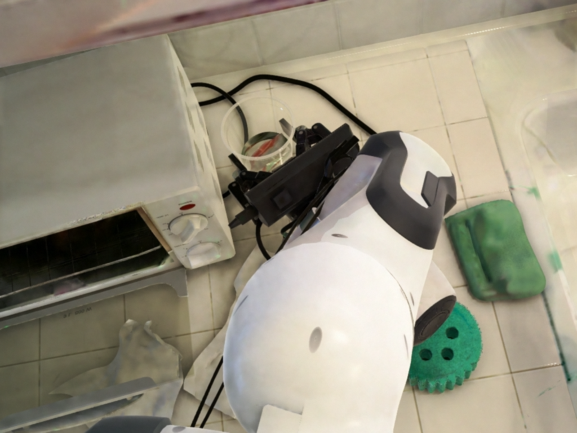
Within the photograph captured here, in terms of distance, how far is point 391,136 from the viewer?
2.250 feet

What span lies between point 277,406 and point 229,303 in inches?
22.83

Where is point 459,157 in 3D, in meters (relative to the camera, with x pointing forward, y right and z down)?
(0.983, 0.220, -0.077)

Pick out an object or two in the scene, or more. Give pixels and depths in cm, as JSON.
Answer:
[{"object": "green cloth", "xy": [497, 264], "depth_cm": 89.7}]

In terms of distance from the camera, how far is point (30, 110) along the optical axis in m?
0.861

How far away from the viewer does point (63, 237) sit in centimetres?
97.0

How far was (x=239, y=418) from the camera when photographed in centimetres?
38.8

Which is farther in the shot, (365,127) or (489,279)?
(365,127)

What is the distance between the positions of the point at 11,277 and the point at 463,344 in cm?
54.0

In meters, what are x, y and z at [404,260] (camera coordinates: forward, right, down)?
(0.498, 0.076, 0.028)

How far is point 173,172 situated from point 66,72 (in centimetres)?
19.5

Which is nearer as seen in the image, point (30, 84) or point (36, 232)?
point (36, 232)

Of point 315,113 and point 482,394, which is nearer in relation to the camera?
point 482,394

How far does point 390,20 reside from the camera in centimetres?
102.0

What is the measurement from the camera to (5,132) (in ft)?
2.798

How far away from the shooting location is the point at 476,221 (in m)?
0.925

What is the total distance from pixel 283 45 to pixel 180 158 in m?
0.308

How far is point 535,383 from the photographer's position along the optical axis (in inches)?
33.57
